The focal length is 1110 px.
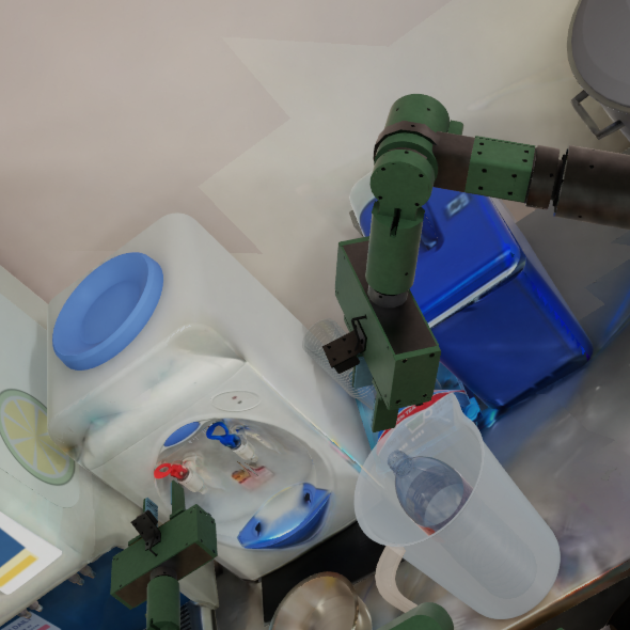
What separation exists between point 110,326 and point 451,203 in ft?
1.818

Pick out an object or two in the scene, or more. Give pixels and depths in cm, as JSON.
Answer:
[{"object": "translucent white pitcher", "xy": [504, 579], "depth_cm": 148.0}]

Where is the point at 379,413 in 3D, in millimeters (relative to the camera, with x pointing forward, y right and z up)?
(1081, 63, -96)

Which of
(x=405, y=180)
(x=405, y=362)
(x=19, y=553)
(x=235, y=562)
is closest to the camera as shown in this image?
(x=405, y=180)

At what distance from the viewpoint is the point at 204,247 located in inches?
68.89

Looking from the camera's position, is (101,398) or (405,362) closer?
(405,362)

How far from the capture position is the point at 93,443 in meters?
1.641

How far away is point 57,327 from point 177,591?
0.479 meters

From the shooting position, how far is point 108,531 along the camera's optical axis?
1680 millimetres

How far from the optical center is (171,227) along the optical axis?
1746 millimetres

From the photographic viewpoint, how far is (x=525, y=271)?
5.302 feet

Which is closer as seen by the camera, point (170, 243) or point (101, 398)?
point (101, 398)

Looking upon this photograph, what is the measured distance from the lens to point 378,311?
0.993 m

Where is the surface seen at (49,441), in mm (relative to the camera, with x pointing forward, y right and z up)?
(1682, -402, -192)

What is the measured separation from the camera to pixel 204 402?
5.331ft

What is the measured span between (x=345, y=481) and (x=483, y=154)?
96.5cm

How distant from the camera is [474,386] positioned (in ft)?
5.766

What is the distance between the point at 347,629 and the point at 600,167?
1038 mm
